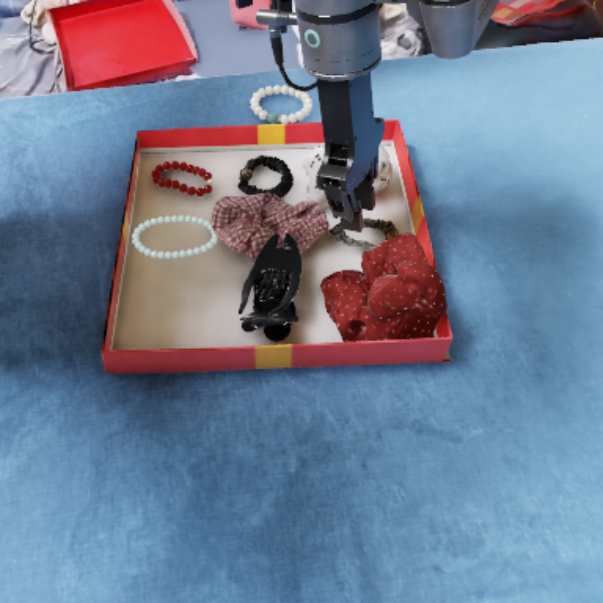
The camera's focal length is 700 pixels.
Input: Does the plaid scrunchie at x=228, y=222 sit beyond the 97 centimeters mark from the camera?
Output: no
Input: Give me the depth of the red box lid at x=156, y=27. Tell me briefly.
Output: About 142.1 centimeters from the camera.
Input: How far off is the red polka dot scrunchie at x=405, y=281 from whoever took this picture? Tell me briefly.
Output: About 52.6 centimeters.
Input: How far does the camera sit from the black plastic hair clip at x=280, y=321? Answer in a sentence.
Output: The camera is 53.4 centimeters from the black plastic hair clip at x=280, y=321.
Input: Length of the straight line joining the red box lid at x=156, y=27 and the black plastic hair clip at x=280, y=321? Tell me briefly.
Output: Approximately 110.1 centimeters.
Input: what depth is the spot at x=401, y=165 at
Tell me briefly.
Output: 68.2 centimeters or so.
